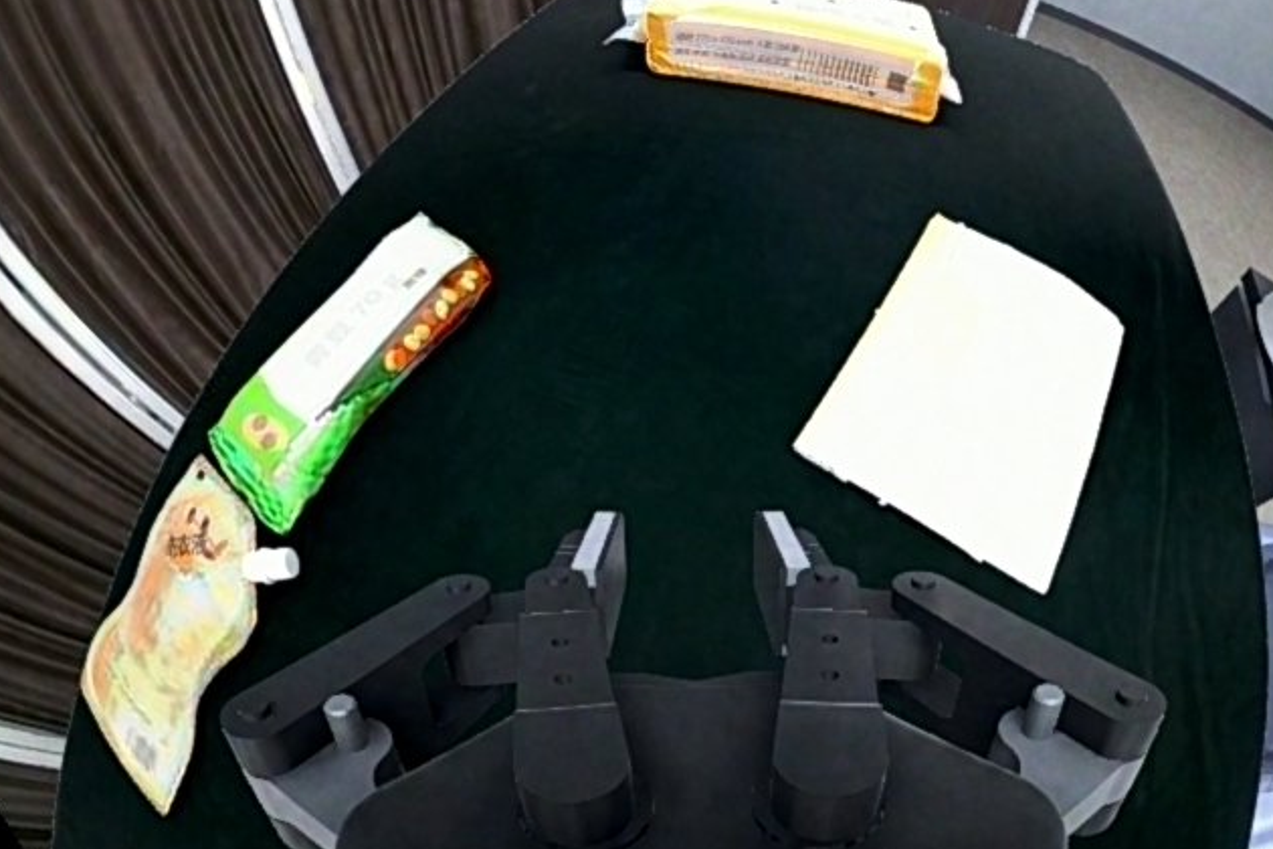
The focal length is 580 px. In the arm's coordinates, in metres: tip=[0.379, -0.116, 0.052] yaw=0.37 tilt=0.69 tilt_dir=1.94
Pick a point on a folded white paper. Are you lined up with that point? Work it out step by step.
Folded white paper: pixel (997, 348)
Where the gripper would land if lowered straight down: (688, 617)
Offset right in the image ≈ 0.183 m
Offset up in the image ≈ 0.140 m
Image right, in the arm's axes = (cos(yaw), sin(yaw)) = (cos(0.37), sin(0.37)) = (0.932, 0.362)
Image up, in the arm's axes = (-sin(yaw), cos(yaw)) = (-0.362, 0.932)
Move = offset right × image right + offset up × image up = 0.183 × (0.932, 0.362) + 0.140 × (-0.362, 0.932) = (0.120, 0.197) m
Goal = tip + move = (0.379, -0.116) + (0.120, 0.197) = (0.499, 0.081) m
Length of the move = √(0.120² + 0.197²) = 0.231 m
Lined up (within 0.02 m)? 0.231 ≥ 0.02, so no
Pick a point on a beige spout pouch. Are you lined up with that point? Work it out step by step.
Beige spout pouch: pixel (211, 556)
Where the gripper would land if lowered straight down: (688, 617)
Offset right in the image ≈ -0.250 m
Offset up in the image ≈ 0.002 m
Image right, in the arm's axes = (cos(yaw), sin(yaw)) = (cos(0.37), sin(0.37)) = (0.932, 0.362)
Image up, in the arm's axes = (-sin(yaw), cos(yaw)) = (-0.362, 0.932)
Move = offset right × image right + offset up × image up = -0.250 × (0.932, 0.362) + 0.002 × (-0.362, 0.932) = (-0.234, -0.089) m
Goal = tip + move = (0.379, -0.116) + (-0.234, -0.089) = (0.145, -0.205) m
Length of the move = √((-0.234)² + (-0.089)²) = 0.250 m
Lined up (within 0.02 m)? 0.250 ≥ 0.02, so no
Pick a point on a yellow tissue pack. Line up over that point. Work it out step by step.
Yellow tissue pack: pixel (875, 53)
Where the gripper would land if lowered straight down: (688, 617)
Offset right in the image ≈ 0.153 m
Offset up in the image ≈ 0.407 m
Image right, in the arm's axes = (cos(yaw), sin(yaw)) = (cos(0.37), sin(0.37)) = (0.932, 0.362)
Image up, in the arm's axes = (-sin(yaw), cos(yaw)) = (-0.362, 0.932)
Move = offset right × image right + offset up × image up = 0.153 × (0.932, 0.362) + 0.407 × (-0.362, 0.932) = (-0.005, 0.435) m
Goal = tip + move = (0.379, -0.116) + (-0.005, 0.435) = (0.374, 0.319) m
Length of the move = √((-0.005)² + 0.435²) = 0.435 m
Lined up already (within 0.02 m)? 0.435 ≥ 0.02, so no
